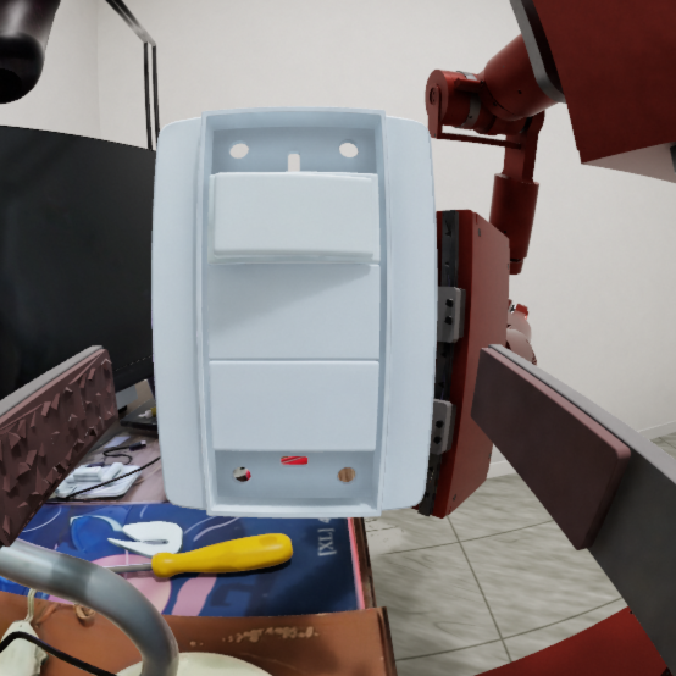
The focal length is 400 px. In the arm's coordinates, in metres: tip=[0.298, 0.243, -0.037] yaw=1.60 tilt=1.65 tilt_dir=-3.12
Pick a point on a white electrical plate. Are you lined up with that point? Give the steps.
White electrical plate: pixel (332, 312)
Spot straight below the gripper: (303, 439)
Offset right in the picture ≈ 0.011 m
Offset up in the picture ≈ 0.004 m
Picture right, in the arm's axes = (cos(yaw), sin(yaw)) = (cos(1.60), sin(1.60)) = (-0.029, 1.000)
Picture up, in the arm's axes = (-sin(yaw), cos(yaw)) = (-1.000, -0.029)
Move = offset right × picture right + offset up × picture up = 0.011 × (-0.029, 1.000) + 0.004 × (-1.000, -0.029) = (-0.004, 0.011) m
Target = tip + move = (0.298, 0.243) + (-0.004, 0.011) = (0.294, 0.254) m
Length of the move = √((-0.004)² + 0.011²) = 0.012 m
Lined up (within 0.02 m)? 0.012 < 0.02, so yes
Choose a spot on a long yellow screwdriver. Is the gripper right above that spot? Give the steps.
Long yellow screwdriver: pixel (266, 550)
Spot straight below the gripper: (303, 439)
Offset right in the picture ≈ -0.042 m
Offset up in the picture ≈ 0.122 m (measured in the arm's xy plane; from this camera angle, the point appears below the landing spot)
Picture right, in the arm's axes = (cos(yaw), sin(yaw)) = (cos(1.60), sin(1.60)) = (-0.029, 1.000)
Picture up, in the arm's axes = (-sin(yaw), cos(yaw)) = (-1.000, -0.029)
Move = offset right × picture right + offset up × picture up = -0.042 × (-0.029, 1.000) + 0.122 × (-1.000, -0.029) = (-0.121, -0.046) m
Target = tip + move = (0.298, 0.243) + (-0.121, -0.046) = (0.177, 0.197) m
Length of the move = √((-0.121)² + (-0.046)²) = 0.129 m
Lined up (within 0.02 m)? 0.129 ≥ 0.02, so no
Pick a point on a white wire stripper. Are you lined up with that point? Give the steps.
White wire stripper: pixel (151, 538)
Spot straight below the gripper: (303, 439)
Offset right in the picture ≈ -0.148 m
Offset up in the picture ≈ 0.163 m (measured in the arm's xy plane; from this camera angle, the point appears below the landing spot)
Picture right, in the arm's axes = (cos(yaw), sin(yaw)) = (cos(1.60), sin(1.60)) = (-0.029, 1.000)
Picture up, in the arm's axes = (-sin(yaw), cos(yaw)) = (-1.000, -0.029)
Move = offset right × picture right + offset up × picture up = -0.148 × (-0.029, 1.000) + 0.163 × (-1.000, -0.029) = (-0.159, -0.153) m
Target = tip + move = (0.298, 0.243) + (-0.159, -0.153) = (0.139, 0.090) m
Length of the move = √((-0.159)² + (-0.153)²) = 0.221 m
Lined up (within 0.02 m)? 0.221 ≥ 0.02, so no
